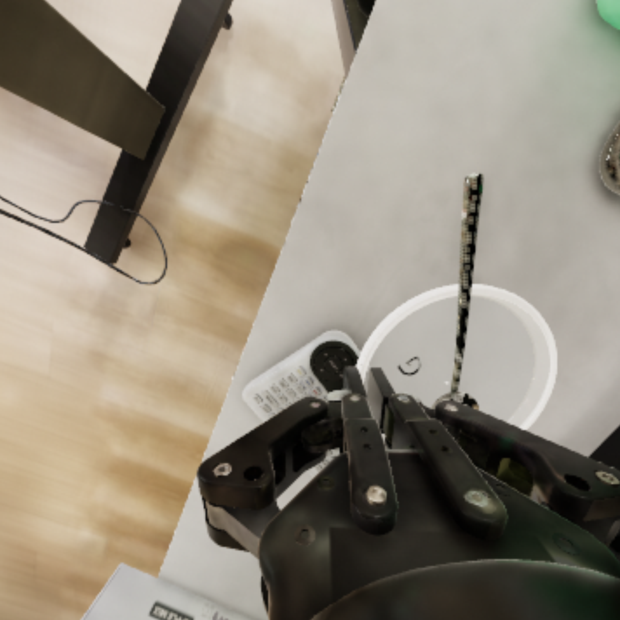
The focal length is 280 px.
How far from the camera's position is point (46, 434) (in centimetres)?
95.3

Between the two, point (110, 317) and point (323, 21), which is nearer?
point (323, 21)

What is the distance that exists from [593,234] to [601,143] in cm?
5.2

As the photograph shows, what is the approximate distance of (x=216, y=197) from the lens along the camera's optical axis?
802 millimetres

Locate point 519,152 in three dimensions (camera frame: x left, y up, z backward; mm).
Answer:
(-129, 91, -194)

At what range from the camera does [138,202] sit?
28.25 inches

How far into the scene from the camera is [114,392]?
0.912m

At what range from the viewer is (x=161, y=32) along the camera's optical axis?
2.472ft

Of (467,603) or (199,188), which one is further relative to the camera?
(199,188)

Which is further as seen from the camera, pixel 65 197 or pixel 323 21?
pixel 65 197

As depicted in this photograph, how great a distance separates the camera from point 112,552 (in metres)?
1.043

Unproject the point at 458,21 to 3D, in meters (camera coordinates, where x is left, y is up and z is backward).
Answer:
(-0.082, 0.154, -0.186)

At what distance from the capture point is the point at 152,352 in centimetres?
88.2

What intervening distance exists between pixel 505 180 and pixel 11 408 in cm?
149.3

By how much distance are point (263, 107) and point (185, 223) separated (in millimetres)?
346

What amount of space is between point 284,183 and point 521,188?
669mm

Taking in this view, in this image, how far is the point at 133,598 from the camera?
245 millimetres
